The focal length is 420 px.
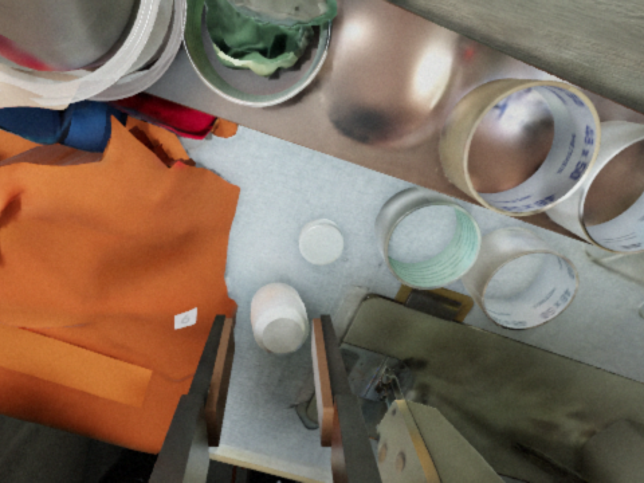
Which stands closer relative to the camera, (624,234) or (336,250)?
(624,234)

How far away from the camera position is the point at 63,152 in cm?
31.9

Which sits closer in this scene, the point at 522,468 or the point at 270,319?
the point at 270,319

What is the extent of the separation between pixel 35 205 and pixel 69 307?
112mm

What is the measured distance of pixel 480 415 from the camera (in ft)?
1.674

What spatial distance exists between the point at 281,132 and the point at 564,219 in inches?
8.14

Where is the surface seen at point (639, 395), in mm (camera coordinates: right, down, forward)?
(357, 174, 514)

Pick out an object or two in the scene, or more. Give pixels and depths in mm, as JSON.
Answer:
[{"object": "orange fabric strip", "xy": [129, 389], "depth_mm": 442}, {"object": "brown tape core", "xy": [582, 140], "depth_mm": 283}]

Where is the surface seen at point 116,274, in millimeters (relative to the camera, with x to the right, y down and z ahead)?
(-190, 30, 373)

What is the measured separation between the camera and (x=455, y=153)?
0.281 metres

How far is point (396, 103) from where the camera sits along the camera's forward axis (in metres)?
0.295

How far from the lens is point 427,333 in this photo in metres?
0.458

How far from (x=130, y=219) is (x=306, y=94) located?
16.8 cm

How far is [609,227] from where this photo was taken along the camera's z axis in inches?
13.27

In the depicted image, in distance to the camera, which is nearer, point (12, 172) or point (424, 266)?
point (12, 172)

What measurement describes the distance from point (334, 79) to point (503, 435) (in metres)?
0.465

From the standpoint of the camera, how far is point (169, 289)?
1.279 ft

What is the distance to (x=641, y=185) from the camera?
33.5 cm
